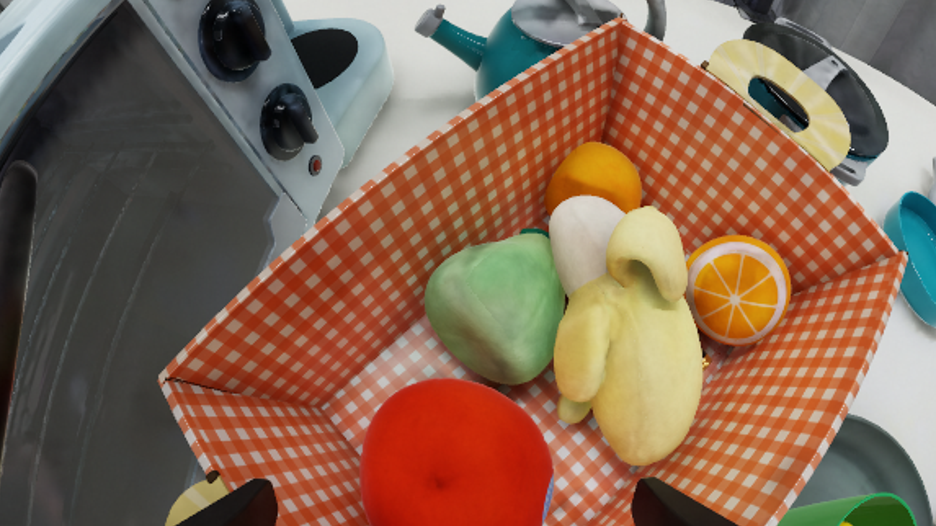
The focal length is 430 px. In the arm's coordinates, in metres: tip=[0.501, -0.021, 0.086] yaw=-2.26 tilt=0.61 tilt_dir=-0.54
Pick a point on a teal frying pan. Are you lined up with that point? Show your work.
Teal frying pan: at (915, 232)
Where the gripper would land if it went straight down: (465, 493)
Offset right in the image ~ 0.386 m
Offset up in the image ~ 0.147 m
Image right, in the arm's axes = (cos(yaw), sin(yaw)) = (cos(-2.26), sin(-2.26)) = (-0.636, -0.772)
Image up, in the arm's axes = (-sin(yaw), cos(yaw)) = (0.772, -0.636)
Move = offset right * image right + offset up * image up = 0.386 * (-0.636, -0.772) + 0.147 * (0.772, -0.636) = (-0.132, -0.391) m
Goal = tip + move = (0.501, -0.021) + (-0.132, -0.391) = (0.369, -0.412) m
Length of the move = sqrt((-0.132)**2 + (-0.391)**2) = 0.413 m
Lined up (within 0.02 m)? 0.413 >= 0.02, so no
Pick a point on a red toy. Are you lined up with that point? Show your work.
Red toy: at (436, 484)
Where the gripper would land if it went straight down: (465, 493)
Offset right in the image ~ -0.009 m
Offset up in the image ~ 0.003 m
Image right, in the arm's axes = (cos(yaw), sin(yaw)) = (cos(-2.26), sin(-2.26)) = (-0.636, -0.772)
Image up, in the arm's axes = (-sin(yaw), cos(yaw)) = (0.772, -0.636)
Move = offset right * image right + offset up * image up = -0.009 * (-0.636, -0.772) + 0.003 * (0.772, -0.636) = (0.008, 0.005) m
Goal = tip + move = (0.501, -0.021) + (0.008, 0.005) = (0.509, -0.016) m
Length of the move = sqrt(0.008**2 + 0.005**2) = 0.009 m
Lined up (within 0.02 m)? 0.009 < 0.02, so yes
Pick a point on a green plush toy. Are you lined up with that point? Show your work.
Green plush toy: at (495, 281)
Where the gripper would land if it went straight down: (465, 493)
Offset right in the image ~ 0.011 m
Offset up in the image ~ 0.076 m
Image right, in the arm's axes = (cos(yaw), sin(yaw)) = (cos(-2.26), sin(-2.26)) = (-0.636, -0.772)
Image up, in the arm's axes = (-sin(yaw), cos(yaw)) = (0.772, -0.636)
Move = offset right * image right + offset up * image up = 0.011 * (-0.636, -0.772) + 0.076 * (0.772, -0.636) = (0.052, -0.057) m
Goal = tip + move = (0.501, -0.021) + (0.052, -0.057) = (0.553, -0.078) m
Length of the move = sqrt(0.052**2 + (-0.057)**2) = 0.077 m
Lined up (within 0.02 m)? 0.077 >= 0.02, so no
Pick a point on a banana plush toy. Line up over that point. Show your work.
Banana plush toy: at (624, 262)
Where the gripper would land if it went straight down: (465, 493)
Offset right in the image ~ 0.059 m
Offset up in the image ~ 0.079 m
Image right, in the arm's axes = (cos(yaw), sin(yaw)) = (cos(-2.26), sin(-2.26)) = (-0.636, -0.772)
Image up, in the arm's axes = (-sin(yaw), cos(yaw)) = (0.772, -0.636)
Move = offset right * image right + offset up * image up = 0.059 * (-0.636, -0.772) + 0.079 * (0.772, -0.636) = (0.023, -0.096) m
Goal = tip + move = (0.501, -0.021) + (0.023, -0.096) = (0.524, -0.117) m
Length of the move = sqrt(0.023**2 + (-0.096)**2) = 0.099 m
Lined up before the move (within 0.02 m)? 0.099 >= 0.02, so no
